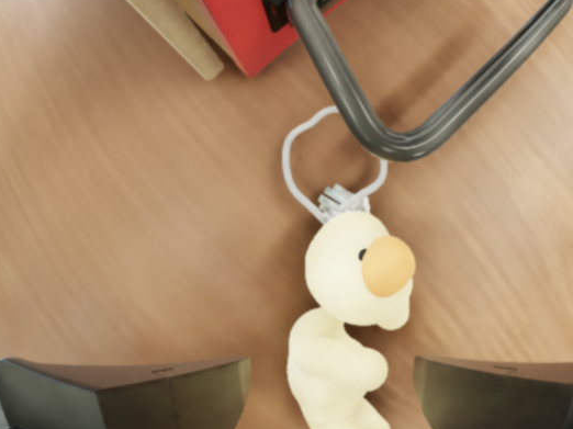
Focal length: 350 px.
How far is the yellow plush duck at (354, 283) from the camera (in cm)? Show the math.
True span ≈ 3.0 cm
Edges: (307, 285), (412, 282)
Apparent span = √((412 - 307)² + (285 - 282)²) = 105 px
Depth = focal length × true span / apparent span = 350 × 3.0 / 105 = 10.0 cm
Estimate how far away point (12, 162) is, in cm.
12.4
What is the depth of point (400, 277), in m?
0.084
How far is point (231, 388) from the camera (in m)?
0.084
